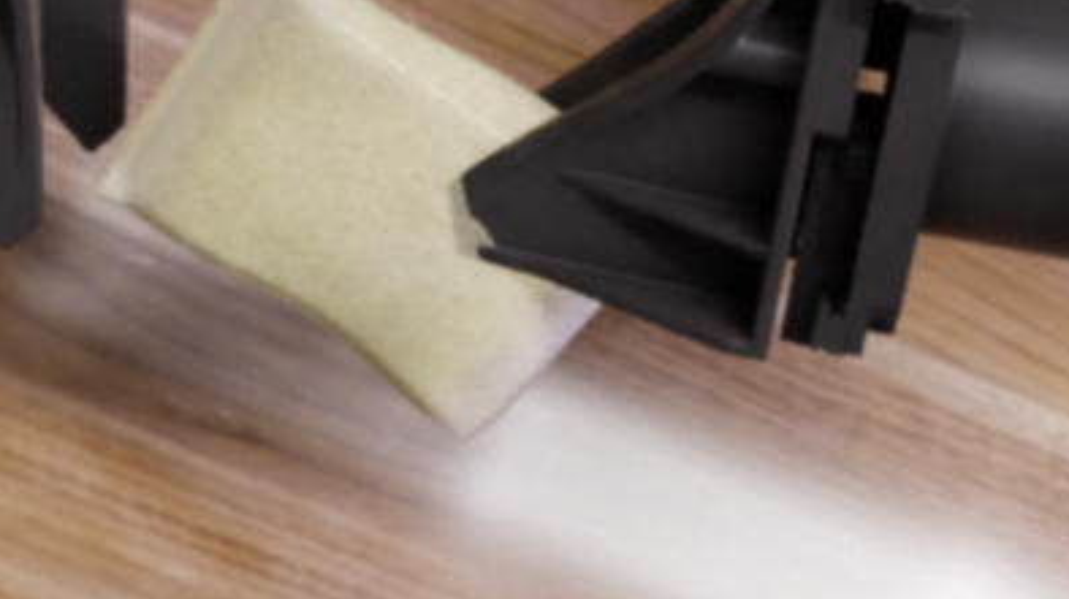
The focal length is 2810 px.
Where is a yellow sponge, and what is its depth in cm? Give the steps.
Position in the image: (313, 166)
Opposite edges: (179, 52), (584, 325)
Size in the image = √((584 − 179)² + (325 − 52)²) = 488 px
True size ≈ 10.6 cm
Depth = focal length × true size ÷ size in the image = 2810 × 10.6 ÷ 488 = 61.0 cm
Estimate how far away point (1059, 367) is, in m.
0.797
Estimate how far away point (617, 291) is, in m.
0.587
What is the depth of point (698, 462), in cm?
78.7
